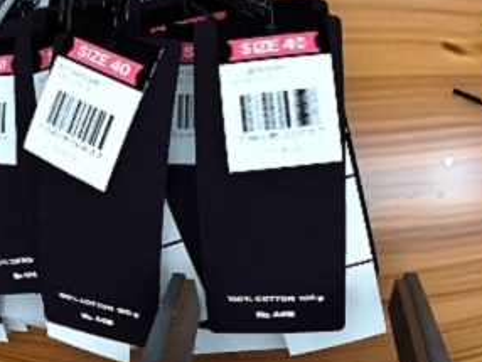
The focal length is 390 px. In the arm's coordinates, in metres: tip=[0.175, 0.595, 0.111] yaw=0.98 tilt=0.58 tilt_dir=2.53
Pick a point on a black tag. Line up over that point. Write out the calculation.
Black tag: at (273, 152)
Where the gripper would land: (293, 282)
Error right in the image ≈ -0.006 m
Error up in the image ≈ 0.044 m
Image right, in the arm's axes = (cos(yaw), sin(yaw)) = (cos(0.98), sin(0.98)) = (0.557, 0.830)
Image up, in the arm's axes = (-sin(yaw), cos(yaw)) = (-0.830, 0.557)
Move = error right × image right + error up × image up = -0.006 × (0.557, 0.830) + 0.044 × (-0.830, 0.557) = (-0.040, 0.020) m
New position = tip + move = (0.175, 0.595) + (-0.040, 0.020) = (0.135, 0.615) m
Length of the move = √((-0.040)² + 0.020²) = 0.045 m
Lined up before the move (within 0.02 m)? 0.045 ≥ 0.02, so no
